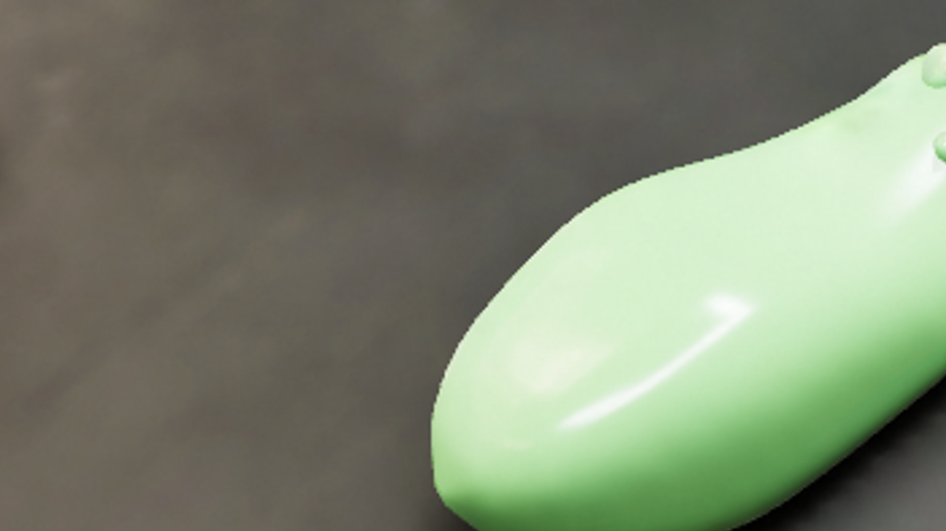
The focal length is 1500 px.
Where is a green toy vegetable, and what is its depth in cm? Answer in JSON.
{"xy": [817, 249], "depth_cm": 14.0}
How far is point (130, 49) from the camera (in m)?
0.228
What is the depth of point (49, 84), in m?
0.223
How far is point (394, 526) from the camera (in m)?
0.156
